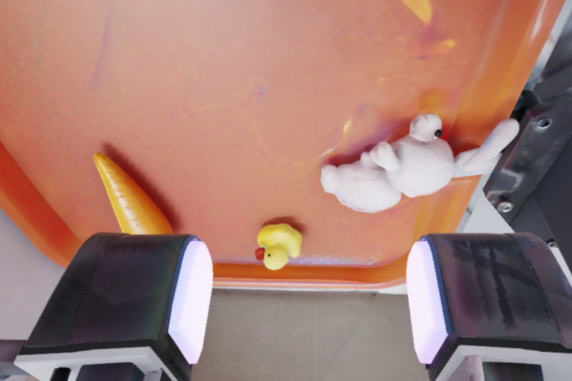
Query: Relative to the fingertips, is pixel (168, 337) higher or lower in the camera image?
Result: lower
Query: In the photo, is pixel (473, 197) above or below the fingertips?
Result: above
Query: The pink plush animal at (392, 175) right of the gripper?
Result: yes
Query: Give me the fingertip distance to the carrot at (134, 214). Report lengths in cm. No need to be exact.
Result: 17 cm
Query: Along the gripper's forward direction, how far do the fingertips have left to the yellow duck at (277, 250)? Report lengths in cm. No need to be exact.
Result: 8 cm
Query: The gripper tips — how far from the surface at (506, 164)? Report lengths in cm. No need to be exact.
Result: 14 cm
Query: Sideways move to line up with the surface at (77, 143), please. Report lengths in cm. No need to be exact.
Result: left: 14 cm
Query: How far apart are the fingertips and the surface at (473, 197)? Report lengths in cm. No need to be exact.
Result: 20 cm
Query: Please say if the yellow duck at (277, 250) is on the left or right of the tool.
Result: left
